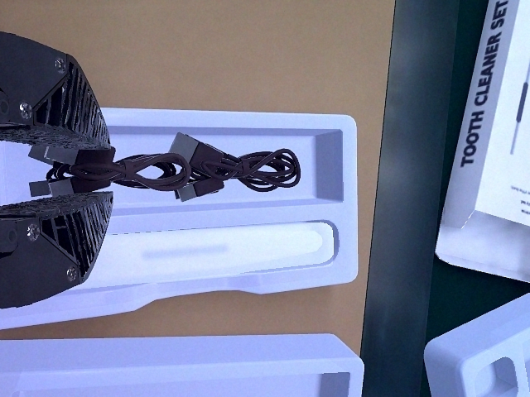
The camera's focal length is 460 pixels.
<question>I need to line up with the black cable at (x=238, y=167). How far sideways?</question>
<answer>Right 5.2cm</answer>
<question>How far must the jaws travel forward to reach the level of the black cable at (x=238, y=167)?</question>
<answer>4.7cm</answer>
